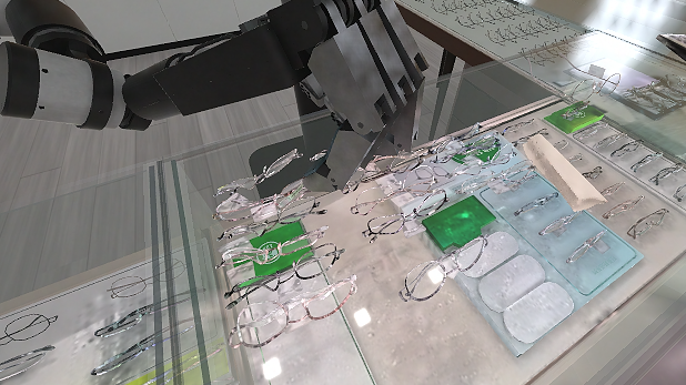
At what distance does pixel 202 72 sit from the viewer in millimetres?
186

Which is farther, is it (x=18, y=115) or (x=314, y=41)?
(x=18, y=115)

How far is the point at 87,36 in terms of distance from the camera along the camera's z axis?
360 mm

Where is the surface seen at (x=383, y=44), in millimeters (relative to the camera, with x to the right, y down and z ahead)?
(26, -93, 170)

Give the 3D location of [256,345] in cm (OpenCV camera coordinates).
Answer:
(-8.3, 15.0, 30.2)

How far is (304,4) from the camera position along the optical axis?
0.433 feet

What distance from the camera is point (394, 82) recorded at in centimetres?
17.3

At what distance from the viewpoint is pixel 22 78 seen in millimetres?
257

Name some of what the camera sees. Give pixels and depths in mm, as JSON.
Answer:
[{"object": "pink folded eyeglasses", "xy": [261, 327], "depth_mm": 298}, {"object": "black folded eyeglasses", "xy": [321, 264], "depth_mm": 340}]

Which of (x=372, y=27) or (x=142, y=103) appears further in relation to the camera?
(x=142, y=103)

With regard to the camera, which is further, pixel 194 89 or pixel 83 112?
pixel 83 112

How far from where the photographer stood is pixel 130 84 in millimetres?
293

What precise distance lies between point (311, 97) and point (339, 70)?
166mm

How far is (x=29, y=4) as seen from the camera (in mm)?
361

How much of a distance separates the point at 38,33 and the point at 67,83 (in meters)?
0.129

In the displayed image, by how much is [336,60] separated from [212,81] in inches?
3.63

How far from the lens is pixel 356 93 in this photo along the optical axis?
0.151 metres

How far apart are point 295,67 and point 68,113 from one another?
0.269 metres
